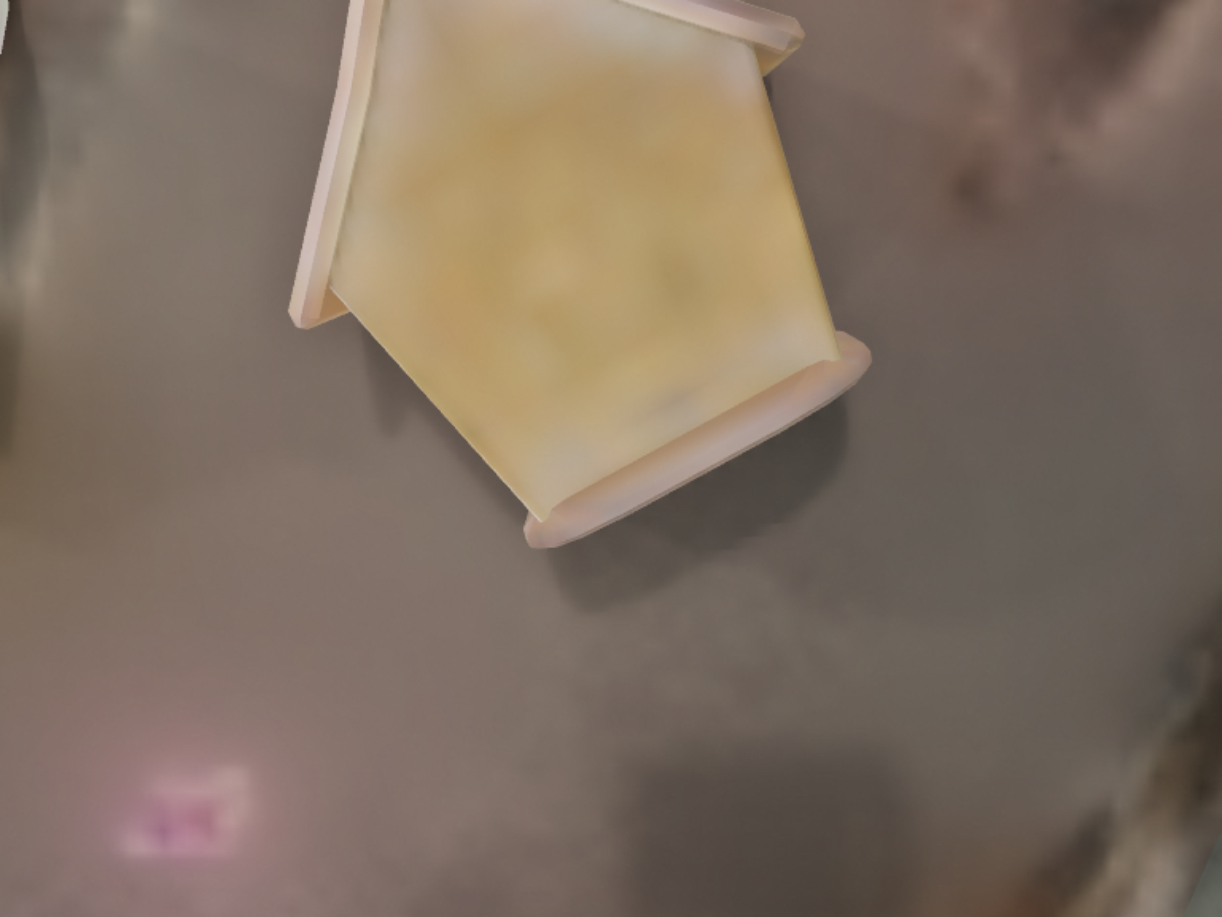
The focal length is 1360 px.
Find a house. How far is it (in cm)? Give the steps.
Pixel: (608, 346)
Edge pixels: (295, 273), (819, 273)
Size in pixels = 819 - 295 = 524 px
Actual size: about 6.4 cm
Distance from the camera = focal length * actual size / size in pixels = 1360 * 6.4 / 524 = 16.6 cm
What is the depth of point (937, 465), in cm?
21.8
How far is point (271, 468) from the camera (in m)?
0.216
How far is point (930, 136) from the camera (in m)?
0.207
